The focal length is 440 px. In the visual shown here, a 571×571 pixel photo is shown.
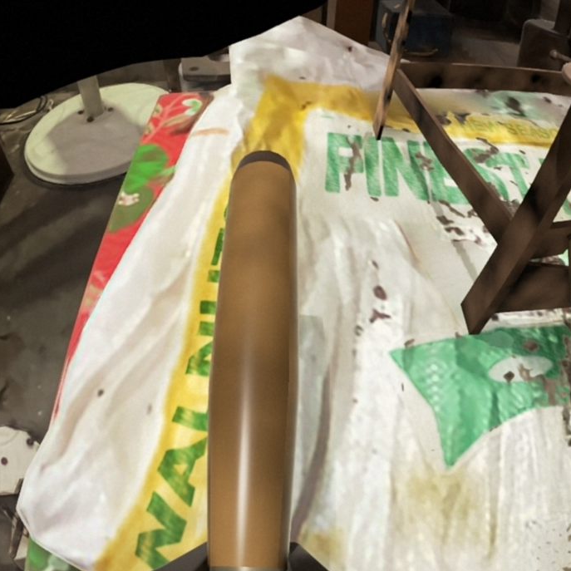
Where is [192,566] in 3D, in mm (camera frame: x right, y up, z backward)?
(-17, -54, -72)

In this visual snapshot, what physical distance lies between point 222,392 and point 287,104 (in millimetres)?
304

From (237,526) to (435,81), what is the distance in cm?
30.3

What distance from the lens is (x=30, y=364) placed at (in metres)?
0.588

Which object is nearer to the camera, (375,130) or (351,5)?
(375,130)

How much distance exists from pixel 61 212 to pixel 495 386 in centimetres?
82.3

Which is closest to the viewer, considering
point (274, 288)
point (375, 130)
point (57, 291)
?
point (274, 288)

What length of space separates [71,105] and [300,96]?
2.869 ft

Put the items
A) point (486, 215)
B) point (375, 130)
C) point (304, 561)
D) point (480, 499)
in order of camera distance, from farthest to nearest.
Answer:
point (375, 130)
point (486, 215)
point (480, 499)
point (304, 561)

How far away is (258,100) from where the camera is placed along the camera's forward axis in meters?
0.352

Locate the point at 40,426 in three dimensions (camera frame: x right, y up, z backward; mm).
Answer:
(-339, -203, -531)

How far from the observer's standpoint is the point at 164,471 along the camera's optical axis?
6.84 inches

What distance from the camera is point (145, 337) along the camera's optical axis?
21.8cm

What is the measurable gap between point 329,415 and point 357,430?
1.5 centimetres

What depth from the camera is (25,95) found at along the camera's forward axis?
0.046 feet

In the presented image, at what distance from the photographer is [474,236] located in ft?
0.853

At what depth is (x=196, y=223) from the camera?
267 millimetres

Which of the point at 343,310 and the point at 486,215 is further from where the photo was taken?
the point at 343,310

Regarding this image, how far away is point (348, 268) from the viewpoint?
9.72 inches

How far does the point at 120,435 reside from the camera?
0.184 meters

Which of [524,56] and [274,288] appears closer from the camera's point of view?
[274,288]

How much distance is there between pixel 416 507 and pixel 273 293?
0.122 metres

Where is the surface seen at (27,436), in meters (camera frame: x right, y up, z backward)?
(-0.348, -0.212, -0.508)
